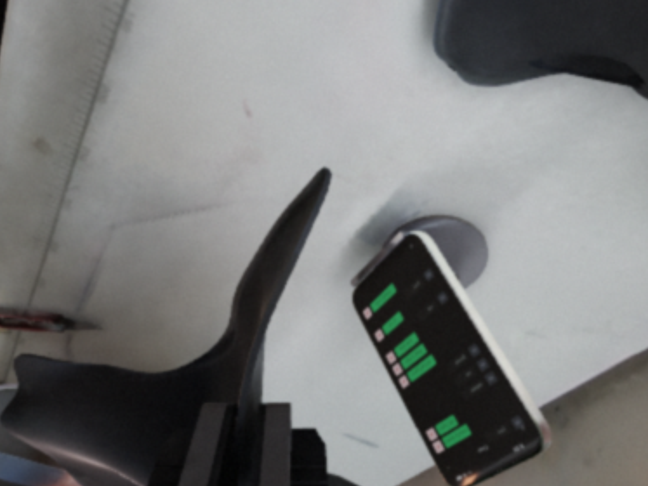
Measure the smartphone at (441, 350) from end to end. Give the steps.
Actual size ≈ 15.5 cm
Endpoints: (389, 254), (505, 470)
Size in pixels = √((505 − 389)² + (470 − 254)²) = 245 px
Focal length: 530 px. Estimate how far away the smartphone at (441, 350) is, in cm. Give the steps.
Distance = focal length × actual size / size in pixels = 530 × 15.5 / 245 = 33.5 cm
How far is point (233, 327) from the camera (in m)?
0.163
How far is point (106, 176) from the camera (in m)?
0.379
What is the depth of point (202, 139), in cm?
35.3
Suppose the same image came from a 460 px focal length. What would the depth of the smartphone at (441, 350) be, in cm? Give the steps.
Distance = focal length × actual size / size in pixels = 460 × 15.5 / 245 = 29.1 cm
